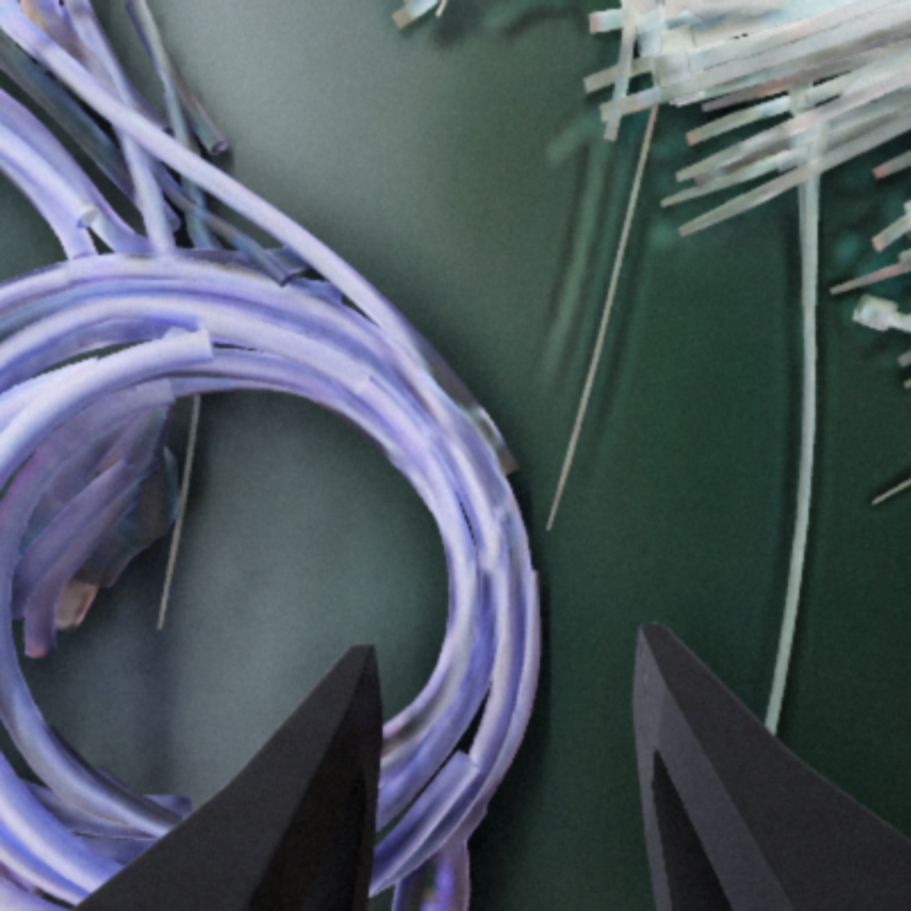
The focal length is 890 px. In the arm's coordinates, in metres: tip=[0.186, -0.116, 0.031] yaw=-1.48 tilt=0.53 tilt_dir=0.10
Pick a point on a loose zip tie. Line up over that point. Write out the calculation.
Loose zip tie: at (798, 527)
Where the gripper would land: (506, 657)
Offset right in the image ≈ 0.042 m
Offset up in the image ≈ 0.016 m
Image right, in the arm's axes = (cos(yaw), sin(yaw)) = (cos(-1.48), sin(-1.48)) = (0.091, -0.996)
Image up, in the arm's axes = (-sin(yaw), cos(yaw)) = (0.996, 0.091)
Move = offset right × image right + offset up × image up = 0.042 × (0.091, -0.996) + 0.016 × (0.996, 0.091) = (0.020, -0.040) m
New position = tip + move = (0.186, -0.116) + (0.020, -0.040) = (0.206, -0.156) m
Length of the move = √(0.020² + (-0.040)²) = 0.045 m
Already lined up (within 0.02 m)? 0.045 ≥ 0.02, so no
